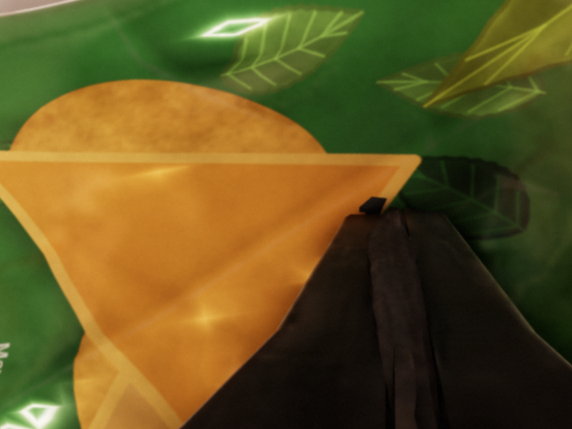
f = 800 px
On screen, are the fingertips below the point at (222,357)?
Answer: No
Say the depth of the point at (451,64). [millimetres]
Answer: 80mm
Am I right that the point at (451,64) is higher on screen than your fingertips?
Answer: Yes
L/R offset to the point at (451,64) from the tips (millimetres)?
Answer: Right: 7mm
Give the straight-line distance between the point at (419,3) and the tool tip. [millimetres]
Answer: 27mm
